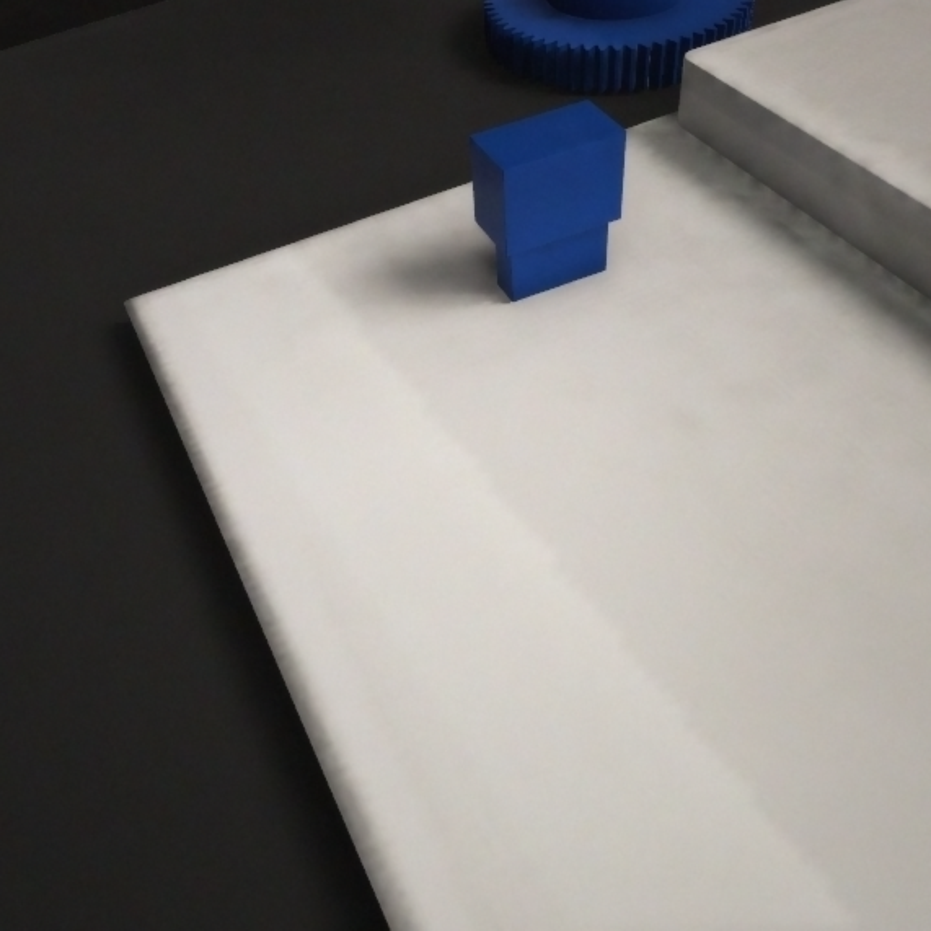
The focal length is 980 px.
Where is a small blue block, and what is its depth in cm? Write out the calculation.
Pixel: (535, 219)
Endpoints: (531, 115), (581, 278)
Apparent size = sqrt((581 - 531)^2 + (278 - 115)^2) = 170 px
Actual size: about 2.8 cm
Distance from the camera = focal length * actual size / apparent size = 980 * 2.8 / 170 = 16.1 cm
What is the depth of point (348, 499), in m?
0.135
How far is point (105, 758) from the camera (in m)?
0.119
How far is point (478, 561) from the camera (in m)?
0.125
